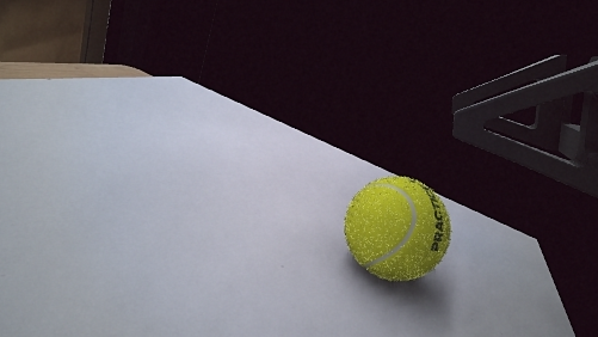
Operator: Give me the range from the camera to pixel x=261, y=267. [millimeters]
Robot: 224
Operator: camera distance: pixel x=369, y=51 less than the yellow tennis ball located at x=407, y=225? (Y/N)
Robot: N.
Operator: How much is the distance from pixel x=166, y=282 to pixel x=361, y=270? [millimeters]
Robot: 124
